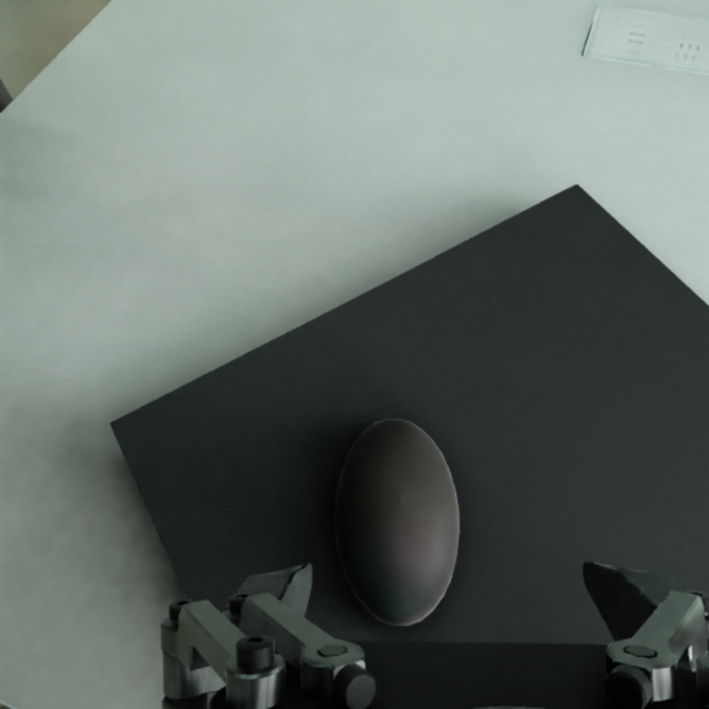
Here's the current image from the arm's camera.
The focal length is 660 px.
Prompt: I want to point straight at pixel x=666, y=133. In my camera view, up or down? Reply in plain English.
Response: Up, as the camera sees it.

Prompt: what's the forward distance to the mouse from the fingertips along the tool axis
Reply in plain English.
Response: 2.8 in.

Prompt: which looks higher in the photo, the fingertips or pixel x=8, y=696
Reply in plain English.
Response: In the photo, the fingertips appear higher than pixel x=8, y=696.

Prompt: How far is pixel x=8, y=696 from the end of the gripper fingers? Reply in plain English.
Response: My estimate: 9.3 in.

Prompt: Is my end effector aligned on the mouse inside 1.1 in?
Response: yes

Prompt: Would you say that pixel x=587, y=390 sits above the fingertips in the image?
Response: Yes.

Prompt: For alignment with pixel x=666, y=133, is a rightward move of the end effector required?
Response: yes

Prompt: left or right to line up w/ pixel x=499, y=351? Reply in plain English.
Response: Looks like right.

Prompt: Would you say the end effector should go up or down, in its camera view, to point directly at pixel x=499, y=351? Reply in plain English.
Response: Camera frame says up.

